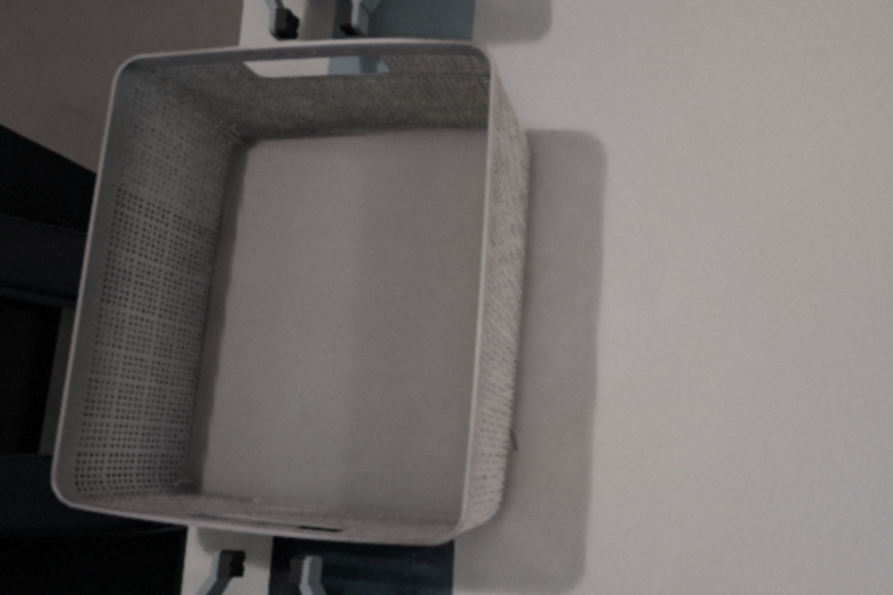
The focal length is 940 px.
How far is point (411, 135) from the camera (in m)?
0.762
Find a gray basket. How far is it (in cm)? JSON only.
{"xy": [322, 388], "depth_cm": 74.0}
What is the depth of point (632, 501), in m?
0.673
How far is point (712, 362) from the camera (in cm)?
67.7
